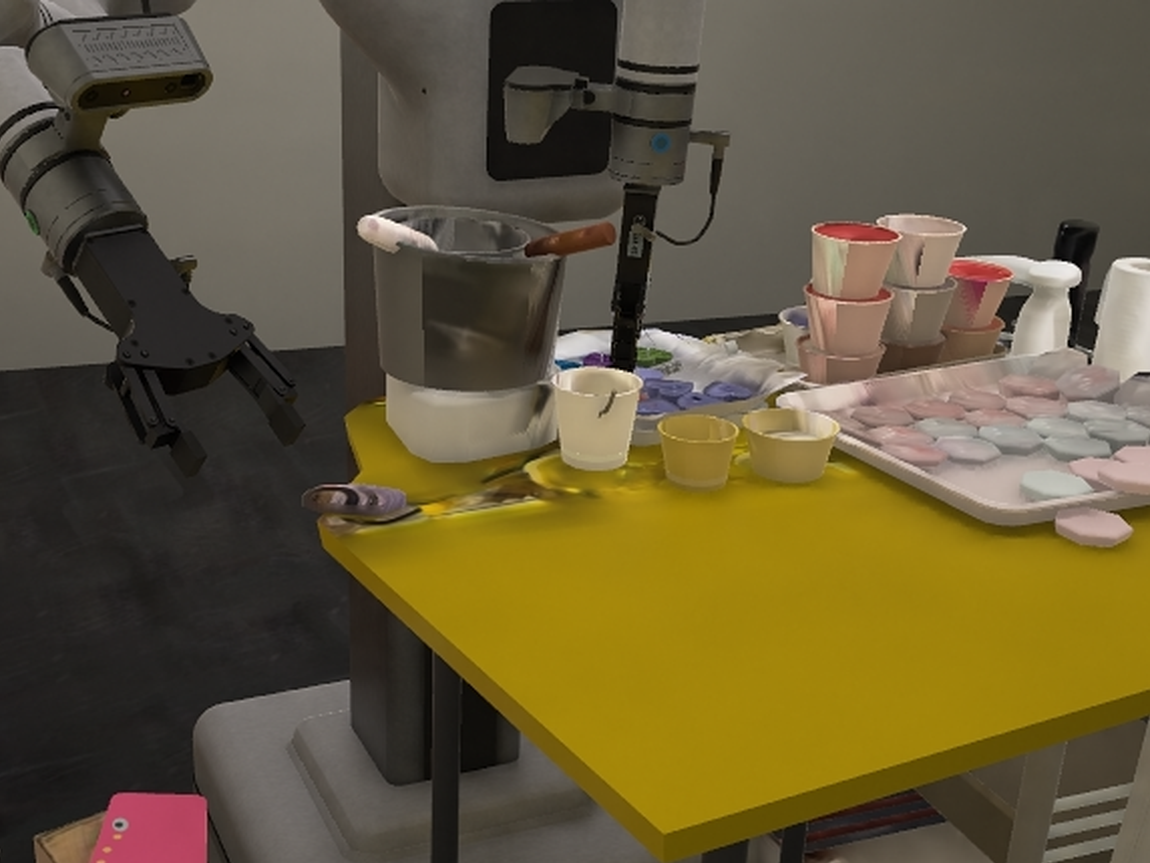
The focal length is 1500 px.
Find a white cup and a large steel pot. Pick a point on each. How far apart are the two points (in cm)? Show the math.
White cup: pixel (586, 397), depth ≈ 105.7 cm
Large steel pot: pixel (423, 308), depth ≈ 106.7 cm
Gap across the image ≈ 13.1 cm
Depth gap = 106.7 - 105.7 = 1.0 cm
Total distance = √(gap across the image² + depth gap²) = √(13.1² + 1.0²) = 13.1 cm
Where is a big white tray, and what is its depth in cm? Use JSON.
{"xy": [994, 495], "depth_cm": 104.4}
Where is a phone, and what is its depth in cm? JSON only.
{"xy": [157, 845], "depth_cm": 108.0}
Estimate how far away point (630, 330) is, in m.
1.120
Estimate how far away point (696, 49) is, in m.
1.054
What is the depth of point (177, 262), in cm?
86.0
